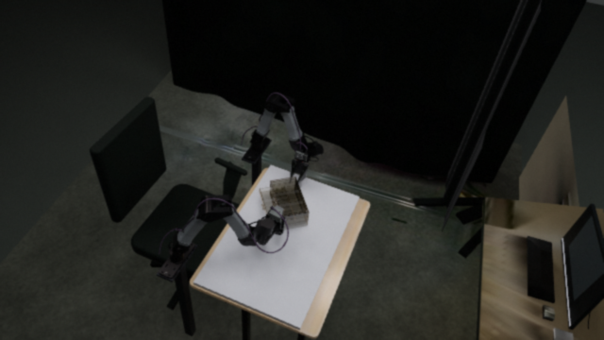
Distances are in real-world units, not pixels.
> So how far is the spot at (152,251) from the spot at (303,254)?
0.80 meters
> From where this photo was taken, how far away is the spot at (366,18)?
3.05 meters
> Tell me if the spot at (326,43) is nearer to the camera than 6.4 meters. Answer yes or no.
Yes
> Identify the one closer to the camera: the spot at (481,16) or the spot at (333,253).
The spot at (333,253)
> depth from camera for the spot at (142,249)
2.53 meters
